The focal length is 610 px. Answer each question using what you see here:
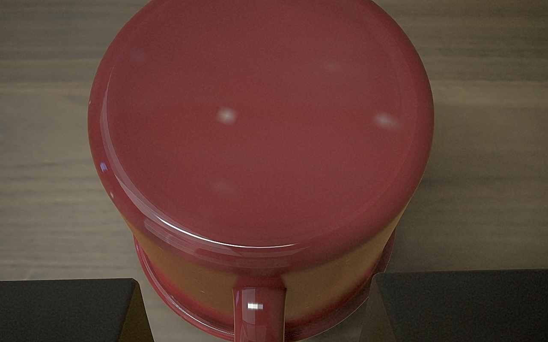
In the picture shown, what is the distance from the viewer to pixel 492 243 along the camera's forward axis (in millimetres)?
239

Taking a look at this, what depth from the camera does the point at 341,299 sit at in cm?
18.4

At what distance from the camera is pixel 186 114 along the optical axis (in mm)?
138

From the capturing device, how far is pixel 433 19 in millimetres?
282

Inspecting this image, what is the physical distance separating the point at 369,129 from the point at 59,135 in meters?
0.169

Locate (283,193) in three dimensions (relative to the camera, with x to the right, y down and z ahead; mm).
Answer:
(2, 5, 131)

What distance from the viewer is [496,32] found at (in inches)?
10.95

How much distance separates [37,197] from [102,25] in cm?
8.7

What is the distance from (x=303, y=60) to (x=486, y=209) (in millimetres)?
134

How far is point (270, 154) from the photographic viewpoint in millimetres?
134

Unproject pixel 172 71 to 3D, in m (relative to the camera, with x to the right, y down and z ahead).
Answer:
(-0.024, -0.023, 0.142)

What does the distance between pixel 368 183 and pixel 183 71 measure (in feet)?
0.164

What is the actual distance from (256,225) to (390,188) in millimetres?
29

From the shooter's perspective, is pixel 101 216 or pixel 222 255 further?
pixel 101 216

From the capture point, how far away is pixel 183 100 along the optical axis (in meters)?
0.139

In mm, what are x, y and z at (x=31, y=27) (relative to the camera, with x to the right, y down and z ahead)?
(-113, -67, 286)

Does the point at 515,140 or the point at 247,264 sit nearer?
the point at 247,264

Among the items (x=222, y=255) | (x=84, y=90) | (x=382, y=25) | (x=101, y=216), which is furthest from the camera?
(x=84, y=90)

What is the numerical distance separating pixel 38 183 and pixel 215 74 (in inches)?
5.60

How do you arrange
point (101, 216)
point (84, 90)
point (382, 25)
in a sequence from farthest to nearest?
point (84, 90) > point (101, 216) > point (382, 25)

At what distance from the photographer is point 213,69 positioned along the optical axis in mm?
143

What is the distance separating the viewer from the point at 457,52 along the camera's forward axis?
27.4cm

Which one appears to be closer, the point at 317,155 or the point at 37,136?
the point at 317,155
